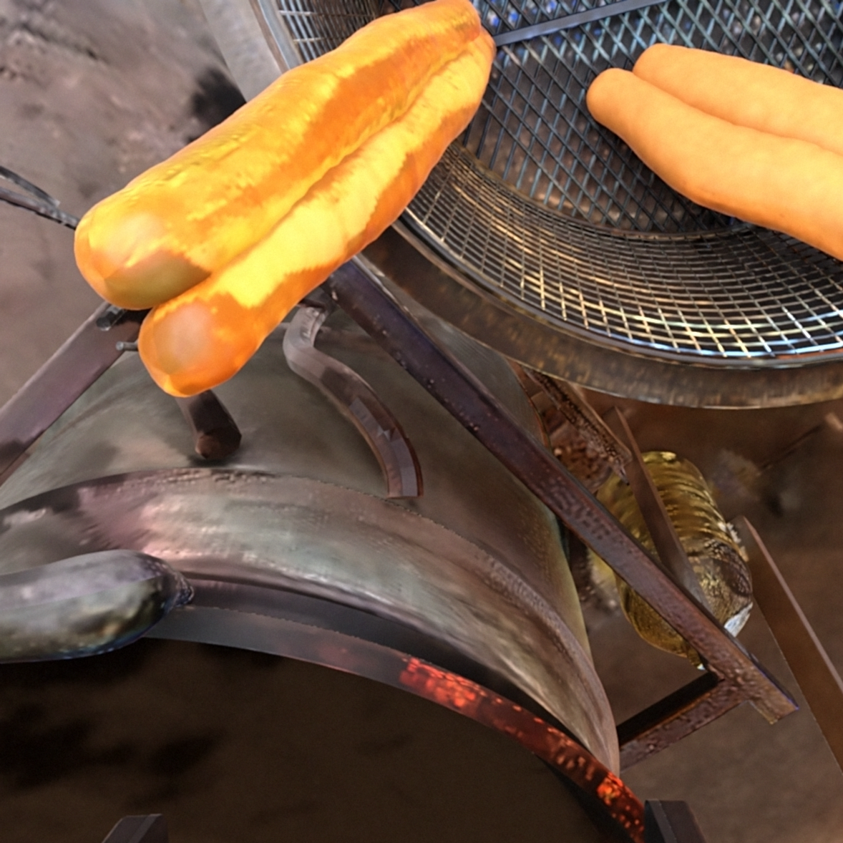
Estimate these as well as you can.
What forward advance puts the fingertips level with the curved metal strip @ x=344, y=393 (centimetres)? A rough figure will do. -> The curved metal strip @ x=344, y=393 lies ahead of the gripper tips, along the gripper axis, by 41 cm.
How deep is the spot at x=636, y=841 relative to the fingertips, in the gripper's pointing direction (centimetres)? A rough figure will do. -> The forward distance from the fingertips along the tool axis to the spot at x=636, y=841 is 29 cm.
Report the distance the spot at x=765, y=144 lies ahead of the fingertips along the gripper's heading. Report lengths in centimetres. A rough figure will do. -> The fingertips would come level with the spot at x=765, y=144 after a forward move of 28 cm.
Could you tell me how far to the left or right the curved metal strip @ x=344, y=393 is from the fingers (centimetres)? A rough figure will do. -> The lateral move that lines the hand up with the curved metal strip @ x=344, y=393 is 7 cm left.
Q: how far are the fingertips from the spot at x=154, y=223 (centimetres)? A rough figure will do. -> Distance from the claw tips to the spot at x=154, y=223 is estimated at 14 cm.
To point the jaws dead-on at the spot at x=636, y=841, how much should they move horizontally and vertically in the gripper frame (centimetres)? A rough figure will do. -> The sideways and vertical offset from the gripper's axis to the spot at x=636, y=841 is 10 cm right and 16 cm down.
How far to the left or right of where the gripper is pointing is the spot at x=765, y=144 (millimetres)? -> The sideways correction needed to align the end effector with the spot at x=765, y=144 is 151 mm right.
